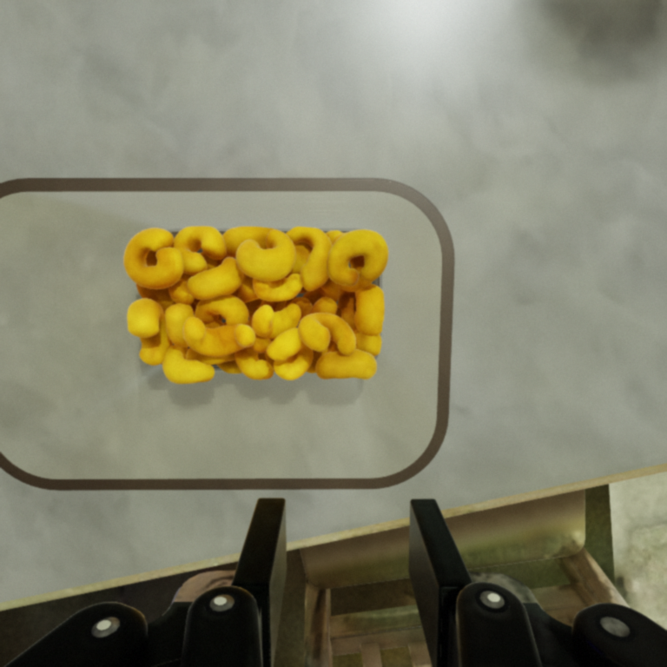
If I drew a straight line from the point at (140, 7) to the puff near (241, 333), how long would it be? In inches, please. Roughly is fine. Leave out the unit.
8
Is the point at (140, 7) nearer than 20 inches to the camera or not?
Yes.
How far away from the viewer does the puff near (241, 333) sit? In inches, please. Roughly is fine. Leave out the unit.
10
Would you say the point at (401, 8) sits under 25 inches away from the camera?
Yes.
